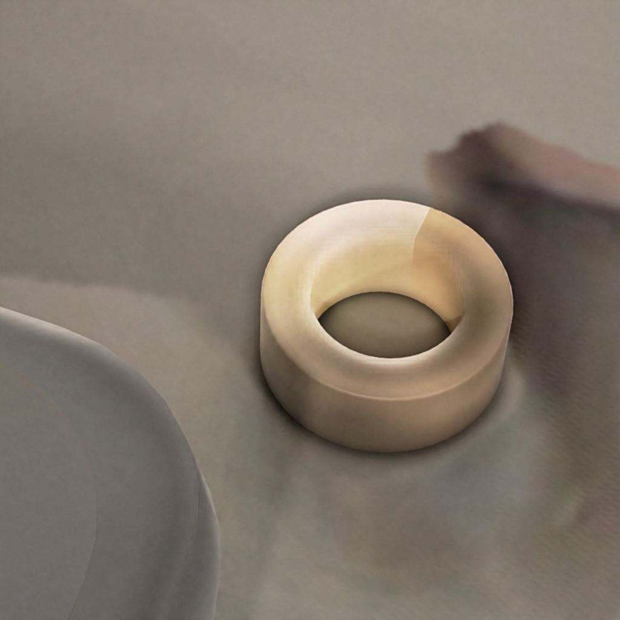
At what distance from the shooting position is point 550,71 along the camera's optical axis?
0.586 metres

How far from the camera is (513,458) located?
1.671 ft

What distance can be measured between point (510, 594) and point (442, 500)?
0.097 feet

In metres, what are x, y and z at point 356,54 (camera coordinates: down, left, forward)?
(-0.073, -0.013, 0.588)

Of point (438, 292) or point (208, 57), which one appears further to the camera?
point (208, 57)

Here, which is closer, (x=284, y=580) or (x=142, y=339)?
(x=284, y=580)

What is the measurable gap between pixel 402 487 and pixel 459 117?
122 millimetres

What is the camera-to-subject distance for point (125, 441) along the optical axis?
1.037ft

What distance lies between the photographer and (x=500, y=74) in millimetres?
585

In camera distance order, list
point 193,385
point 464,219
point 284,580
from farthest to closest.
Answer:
point 464,219 → point 193,385 → point 284,580

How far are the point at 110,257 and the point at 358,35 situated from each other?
105 mm

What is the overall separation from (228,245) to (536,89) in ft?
0.337

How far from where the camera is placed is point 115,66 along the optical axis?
0.582m

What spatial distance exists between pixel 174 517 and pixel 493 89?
29.6 centimetres

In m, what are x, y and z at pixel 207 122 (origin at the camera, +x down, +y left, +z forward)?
(-0.052, 0.028, 0.571)

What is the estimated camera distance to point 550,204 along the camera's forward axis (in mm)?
558

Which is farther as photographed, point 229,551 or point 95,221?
point 95,221

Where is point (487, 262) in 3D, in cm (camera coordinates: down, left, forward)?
(-1.2, -4.4, 51.5)

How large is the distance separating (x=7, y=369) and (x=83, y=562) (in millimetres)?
36

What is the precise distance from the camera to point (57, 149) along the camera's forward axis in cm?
56.4

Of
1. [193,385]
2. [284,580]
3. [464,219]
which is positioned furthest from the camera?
[464,219]

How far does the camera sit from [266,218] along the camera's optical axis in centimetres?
55.2

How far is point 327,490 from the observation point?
502 mm
